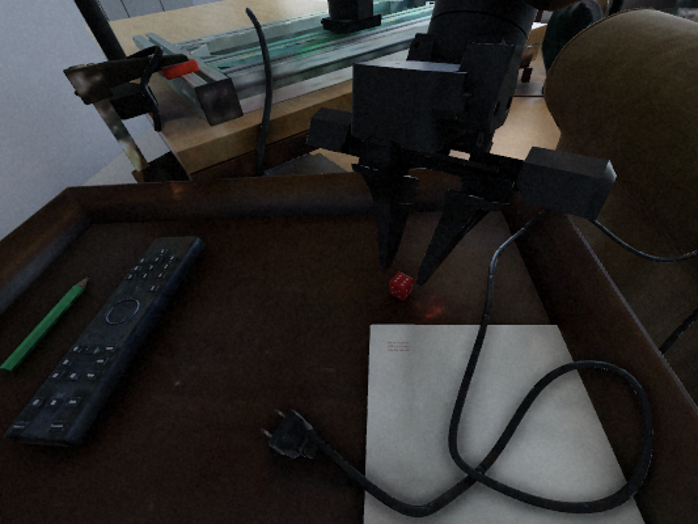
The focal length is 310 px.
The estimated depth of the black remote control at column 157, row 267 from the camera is 11in.
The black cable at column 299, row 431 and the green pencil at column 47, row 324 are 9in apart.
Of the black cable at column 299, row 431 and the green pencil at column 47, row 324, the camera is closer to the black cable.
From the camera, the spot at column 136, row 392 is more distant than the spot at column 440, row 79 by 4in.
